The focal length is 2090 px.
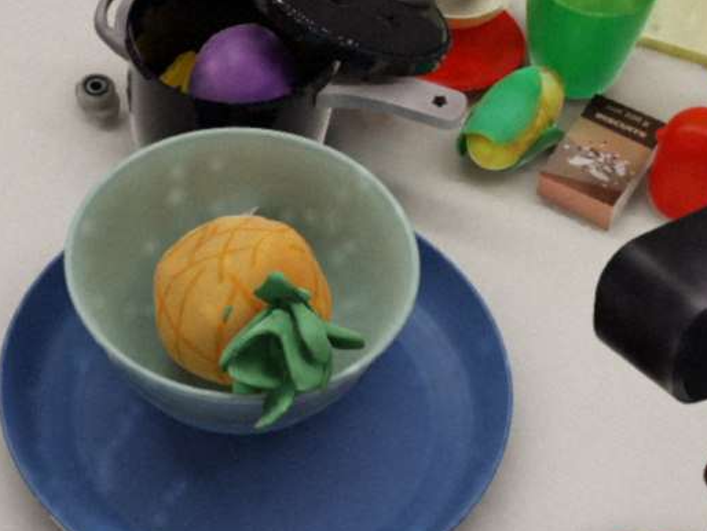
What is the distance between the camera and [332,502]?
1012 mm

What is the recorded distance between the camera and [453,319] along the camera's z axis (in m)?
1.075

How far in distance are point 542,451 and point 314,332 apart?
17.6cm

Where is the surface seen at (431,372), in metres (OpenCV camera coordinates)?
(0.040, 0.054, 1.066)

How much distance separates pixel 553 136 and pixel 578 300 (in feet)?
0.342

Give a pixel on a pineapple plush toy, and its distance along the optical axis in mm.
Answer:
[251,323], 944 mm

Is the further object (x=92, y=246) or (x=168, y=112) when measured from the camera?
(x=168, y=112)

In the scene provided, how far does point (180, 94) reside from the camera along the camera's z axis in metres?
1.072

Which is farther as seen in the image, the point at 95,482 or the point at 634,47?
the point at 634,47

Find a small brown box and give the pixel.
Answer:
(581, 175)

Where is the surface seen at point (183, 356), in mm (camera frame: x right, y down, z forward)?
(-81, 43, 995)

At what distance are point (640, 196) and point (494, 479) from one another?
0.214 meters

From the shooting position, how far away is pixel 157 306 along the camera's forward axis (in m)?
1.011

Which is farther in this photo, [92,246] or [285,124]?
[285,124]

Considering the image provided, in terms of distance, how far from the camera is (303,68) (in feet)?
3.860

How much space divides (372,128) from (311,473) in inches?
9.54

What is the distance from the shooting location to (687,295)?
0.527 m

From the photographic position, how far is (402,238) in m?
1.011

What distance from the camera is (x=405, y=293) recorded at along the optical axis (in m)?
0.990
